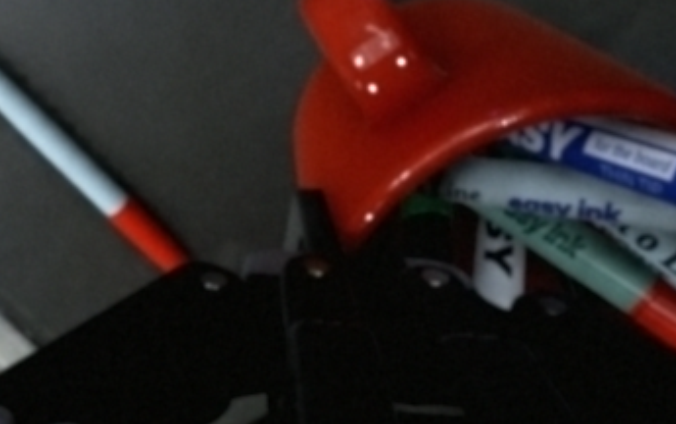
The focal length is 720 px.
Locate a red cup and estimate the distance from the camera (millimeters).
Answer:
[353,106], 174 millimeters

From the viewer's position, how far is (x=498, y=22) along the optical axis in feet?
0.591

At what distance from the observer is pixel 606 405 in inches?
5.25

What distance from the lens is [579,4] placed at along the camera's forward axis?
0.289 m

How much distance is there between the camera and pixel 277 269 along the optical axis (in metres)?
0.137

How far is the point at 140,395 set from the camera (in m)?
0.103

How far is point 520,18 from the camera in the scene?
187 millimetres

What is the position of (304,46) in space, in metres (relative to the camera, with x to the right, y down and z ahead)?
(-0.014, -0.061, 0.270)

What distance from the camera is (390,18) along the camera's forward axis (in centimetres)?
14.9

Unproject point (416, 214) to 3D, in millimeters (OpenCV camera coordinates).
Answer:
(19, 1, 200)

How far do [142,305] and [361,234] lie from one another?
54 millimetres

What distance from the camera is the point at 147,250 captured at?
29.1 cm

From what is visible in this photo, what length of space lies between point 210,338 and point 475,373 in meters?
0.041
